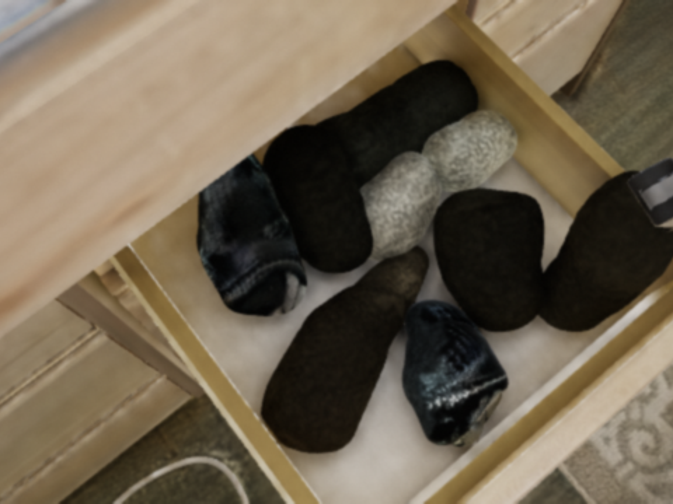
From the camera's viewpoint, is the surface at x=6, y=301 closer in than the dark sock at x=246, y=269? Reply YES or NO.
=> YES
please estimate depth for the surface at x=340, y=98
Give it in inches.
=> Roughly 25 inches
Which is at a greater distance from the camera, the surface at x=590, y=32 or the surface at x=438, y=31?
=> The surface at x=590, y=32
Now find how far the dark sock at x=246, y=269 is from the surface at x=87, y=244. Give it in inches.
=> Roughly 9 inches
Is the distance from the camera to the surface at x=344, y=370 greater than the distance to the surface at x=87, y=244? Reply YES or NO.
=> YES
Estimate the distance between the camera and the surface at x=487, y=268. Give it in inches.
=> Roughly 21 inches
